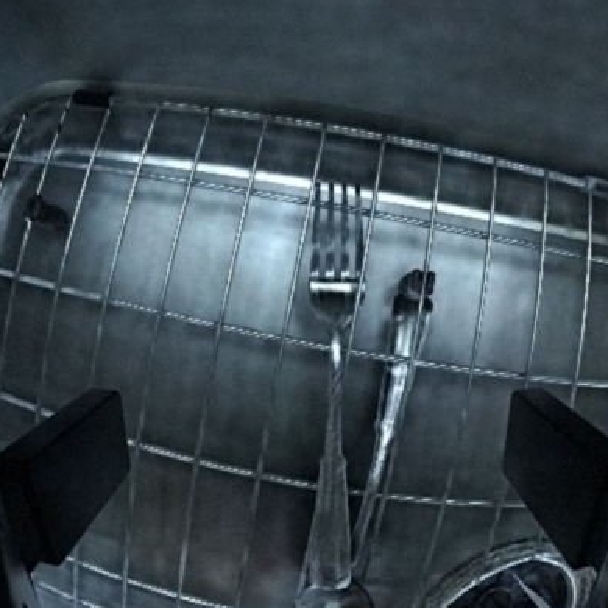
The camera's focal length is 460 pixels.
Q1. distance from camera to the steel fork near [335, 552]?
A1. About 17.5 centimeters.

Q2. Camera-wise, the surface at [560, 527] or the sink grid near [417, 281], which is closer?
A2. Looks like the surface at [560, 527].

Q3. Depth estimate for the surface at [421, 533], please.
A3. Somewhere near 21.0 centimeters.

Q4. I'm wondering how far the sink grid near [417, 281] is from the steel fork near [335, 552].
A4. 12.1 centimeters or so.

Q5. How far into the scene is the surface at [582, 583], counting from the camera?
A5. Maybe 20.5 centimeters.

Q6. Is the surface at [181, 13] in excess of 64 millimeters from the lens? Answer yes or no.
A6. Yes

